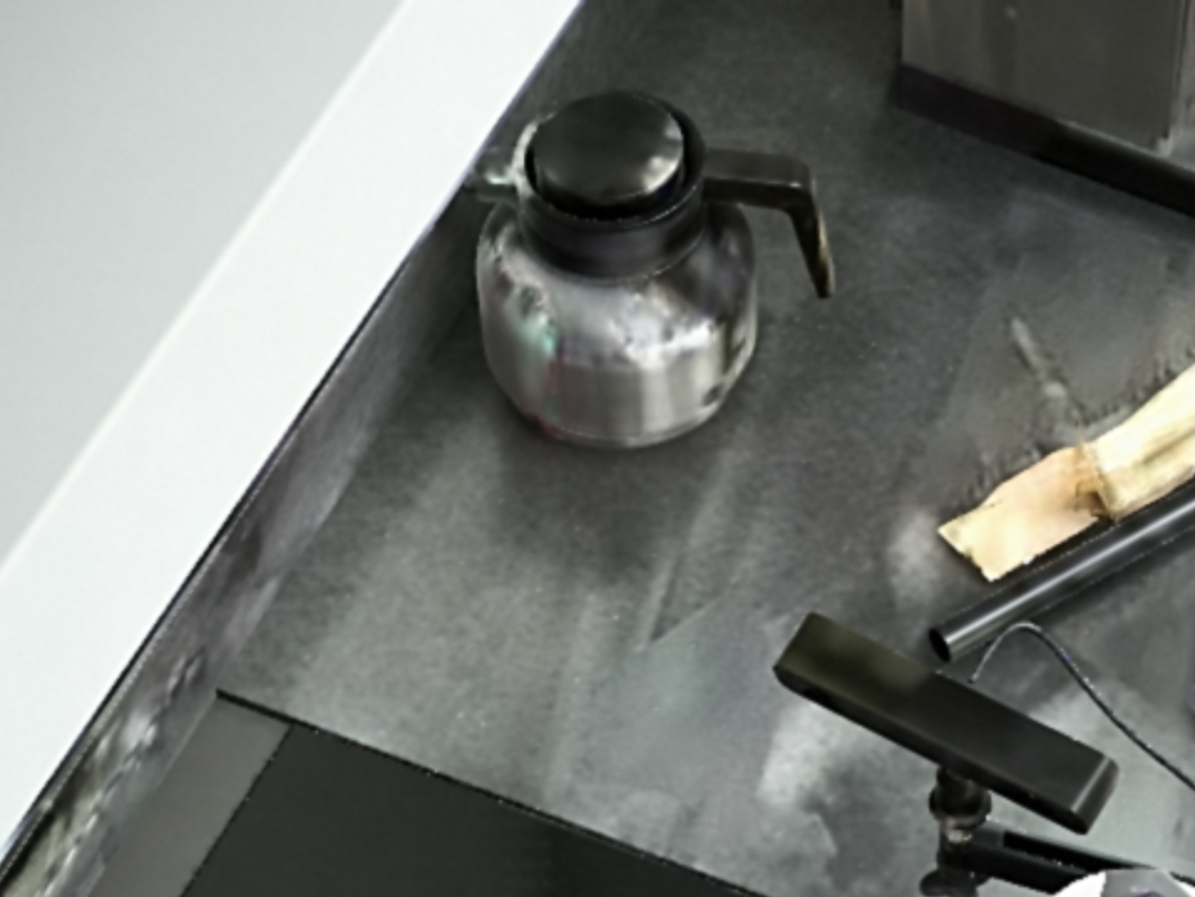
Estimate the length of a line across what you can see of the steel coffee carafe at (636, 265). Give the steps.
True size: about 19.5 cm
Edges: (479, 297), (824, 228)
Size in pixels = sqrt((824 - 479)^2 + (297 - 228)^2) = 352 px
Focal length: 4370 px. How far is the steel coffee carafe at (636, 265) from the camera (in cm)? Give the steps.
Distance = focal length * true size / size in pixels = 4370 * 19.5 / 352 = 242.1 cm
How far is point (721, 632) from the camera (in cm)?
241.8
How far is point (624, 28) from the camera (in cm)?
264.8
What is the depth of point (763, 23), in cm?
267.4
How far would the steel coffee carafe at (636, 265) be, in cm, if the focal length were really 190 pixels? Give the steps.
Distance = focal length * true size / size in pixels = 190 * 19.5 / 352 = 10.5 cm
